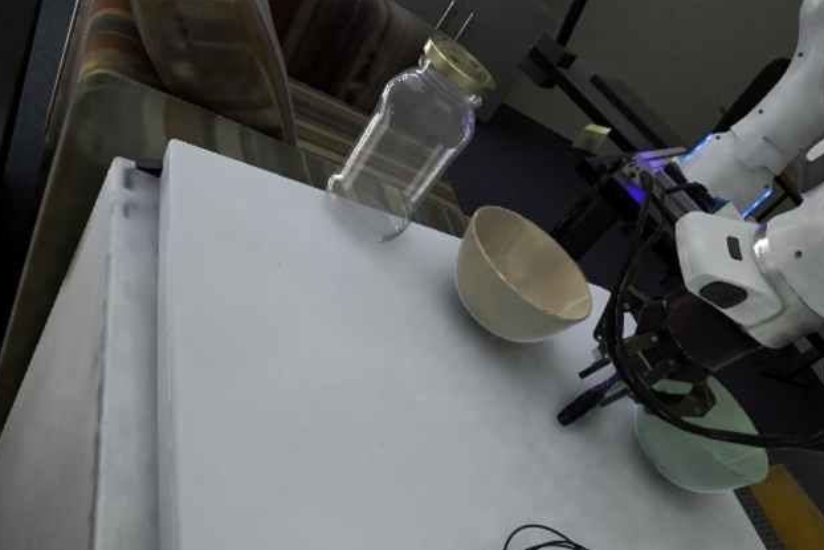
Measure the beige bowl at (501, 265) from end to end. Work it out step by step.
Actual span ≈ 13.0 cm
Endpoints: (466, 230), (565, 329)
Span in the image = √((565 − 466)² + (329 − 230)²) = 140 px
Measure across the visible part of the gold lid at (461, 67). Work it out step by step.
Actual span ≈ 6.4 cm
Endpoints: (427, 39), (491, 92)
Span in the image = √((491 − 427)² + (92 − 39)²) = 83 px
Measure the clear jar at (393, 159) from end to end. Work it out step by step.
Actual span ≈ 16.0 cm
Endpoints: (346, 226), (450, 80)
Span in the image = √((450 − 346)² + (226 − 80)²) = 179 px
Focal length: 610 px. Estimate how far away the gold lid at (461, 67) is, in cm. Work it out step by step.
Distance from the camera = focal length × actual span / span in the image = 610 × 6.4 / 83 = 47.0 cm
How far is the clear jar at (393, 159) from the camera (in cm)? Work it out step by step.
Distance from the camera = focal length × actual span / span in the image = 610 × 16.0 / 179 = 54.5 cm
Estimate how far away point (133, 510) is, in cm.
33.7
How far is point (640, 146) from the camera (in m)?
1.396
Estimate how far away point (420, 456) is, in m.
0.447
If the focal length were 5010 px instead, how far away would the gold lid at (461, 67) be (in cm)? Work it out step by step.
Distance from the camera = focal length × actual span / span in the image = 5010 × 6.4 / 83 = 386.3 cm
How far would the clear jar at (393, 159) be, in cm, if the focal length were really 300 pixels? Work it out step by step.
Distance from the camera = focal length × actual span / span in the image = 300 × 16.0 / 179 = 26.8 cm
